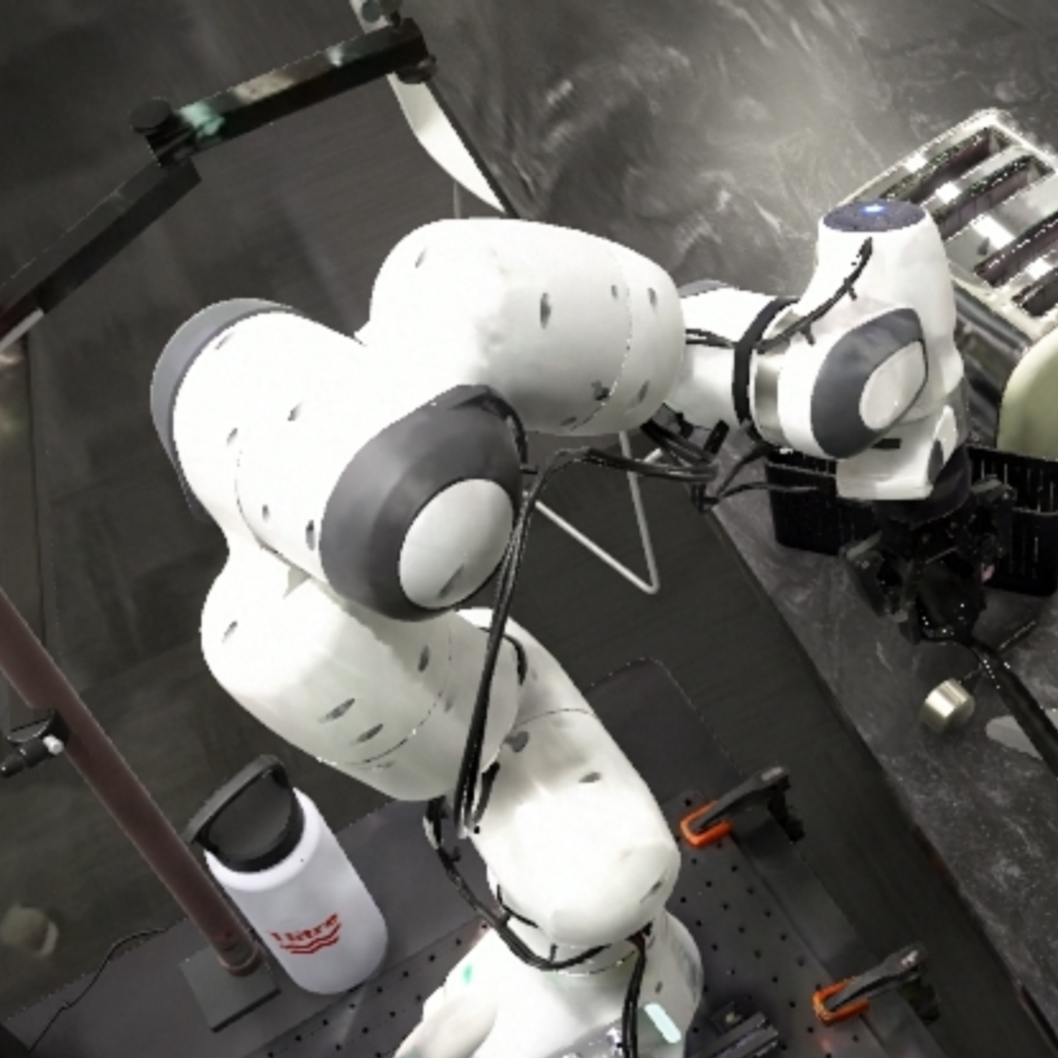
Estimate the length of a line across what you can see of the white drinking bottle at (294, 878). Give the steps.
True size: about 8.9 cm
Edge pixels: (246, 917), (338, 845)
Size in pixels = sqrt((338 - 246)^2 + (917 - 845)^2) = 117 px
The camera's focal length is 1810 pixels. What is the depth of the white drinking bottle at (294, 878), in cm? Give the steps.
Distance from the camera = focal length * true size / size in pixels = 1810 * 8.9 / 117 = 137.7 cm
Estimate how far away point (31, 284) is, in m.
1.435
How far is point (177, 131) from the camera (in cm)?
147.1
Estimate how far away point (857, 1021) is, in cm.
143.6
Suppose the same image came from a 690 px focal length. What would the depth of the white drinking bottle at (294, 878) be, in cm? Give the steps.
Distance from the camera = focal length * true size / size in pixels = 690 * 8.9 / 117 = 52.5 cm
